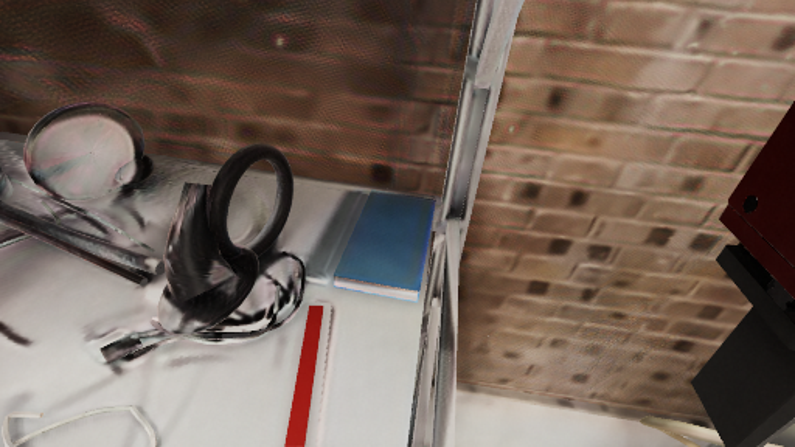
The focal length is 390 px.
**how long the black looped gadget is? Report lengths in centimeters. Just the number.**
21.1

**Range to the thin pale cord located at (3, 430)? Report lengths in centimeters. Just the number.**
31.3

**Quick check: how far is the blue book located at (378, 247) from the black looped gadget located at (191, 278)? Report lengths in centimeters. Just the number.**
22.1

